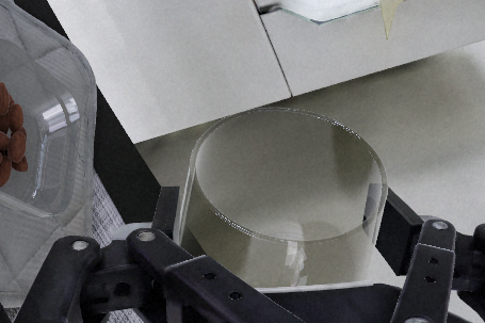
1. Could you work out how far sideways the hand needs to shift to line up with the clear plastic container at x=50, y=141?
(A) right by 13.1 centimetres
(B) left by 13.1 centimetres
B
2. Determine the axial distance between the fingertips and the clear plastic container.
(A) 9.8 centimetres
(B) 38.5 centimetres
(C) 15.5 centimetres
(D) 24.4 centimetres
A
